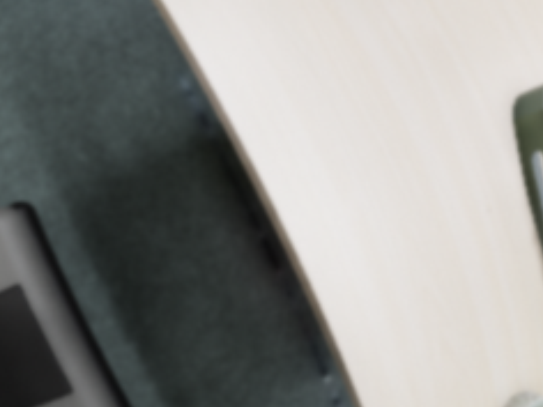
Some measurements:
Which is closer: point <465, 116>, point <182, 28>?
Point <182, 28> is nearer the lens.
Which is closer: point <511, 244>, point <242, 249>?
Point <511, 244> is nearer the lens.
Which is closer: point <258, 111>, point <392, 3>?
Point <258, 111> is nearer the lens.
